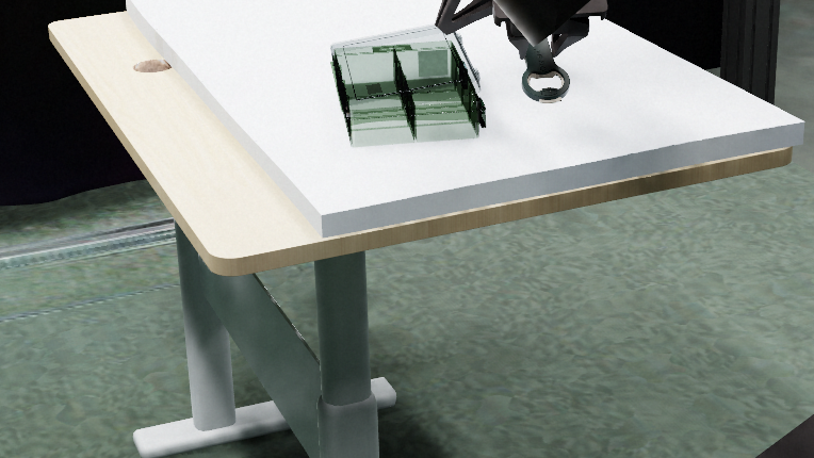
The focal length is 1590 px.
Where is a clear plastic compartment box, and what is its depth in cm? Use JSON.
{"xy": [397, 75], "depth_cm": 158.1}
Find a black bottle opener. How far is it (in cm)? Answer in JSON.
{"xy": [541, 56], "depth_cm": 152.6}
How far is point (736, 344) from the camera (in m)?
2.43
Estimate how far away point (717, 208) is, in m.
2.89
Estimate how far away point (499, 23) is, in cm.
144.4
